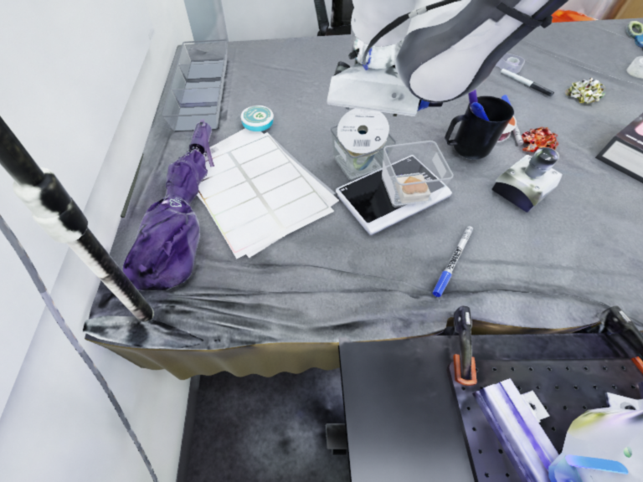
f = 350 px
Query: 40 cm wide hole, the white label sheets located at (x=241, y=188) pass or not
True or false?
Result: True
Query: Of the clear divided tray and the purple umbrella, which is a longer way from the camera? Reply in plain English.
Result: Between the clear divided tray and the purple umbrella, the greater distance from the camera belongs to the clear divided tray.
